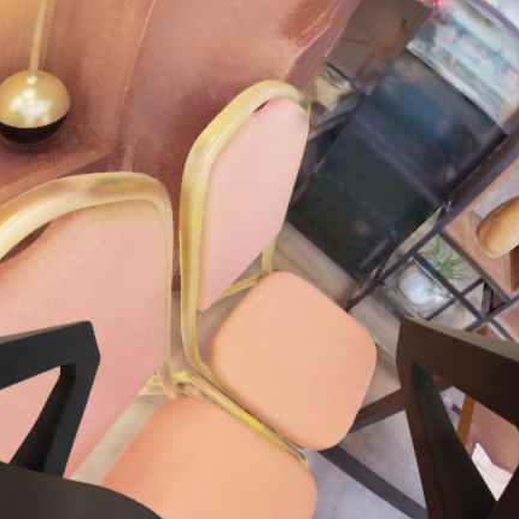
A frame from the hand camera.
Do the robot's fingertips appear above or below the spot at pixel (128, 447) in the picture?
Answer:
Above
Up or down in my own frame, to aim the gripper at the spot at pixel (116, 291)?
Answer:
Down
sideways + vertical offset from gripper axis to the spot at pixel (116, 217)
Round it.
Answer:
16 cm left / 3 cm down
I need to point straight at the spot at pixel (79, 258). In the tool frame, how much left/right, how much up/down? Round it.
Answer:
19 cm left / 6 cm down
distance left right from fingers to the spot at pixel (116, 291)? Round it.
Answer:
18 cm left
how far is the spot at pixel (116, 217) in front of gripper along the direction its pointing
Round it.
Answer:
27 cm
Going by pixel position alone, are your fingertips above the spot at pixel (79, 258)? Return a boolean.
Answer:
False
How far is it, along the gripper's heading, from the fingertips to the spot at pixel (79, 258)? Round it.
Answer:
22 cm
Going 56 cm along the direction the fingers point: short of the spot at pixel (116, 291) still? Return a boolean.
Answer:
False
